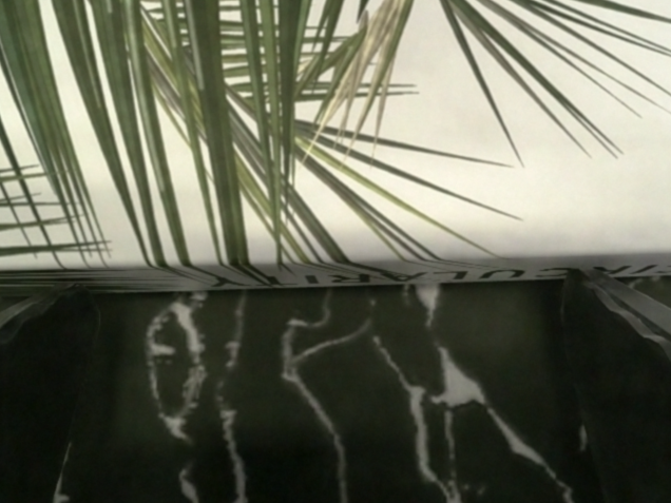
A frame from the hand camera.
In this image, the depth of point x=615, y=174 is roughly 13 centimeters.
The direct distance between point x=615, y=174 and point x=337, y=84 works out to 5 centimeters.
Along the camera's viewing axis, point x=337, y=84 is 13 centimeters out.
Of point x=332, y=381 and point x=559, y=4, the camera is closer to point x=559, y=4.
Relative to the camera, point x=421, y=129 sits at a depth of 13 centimeters.
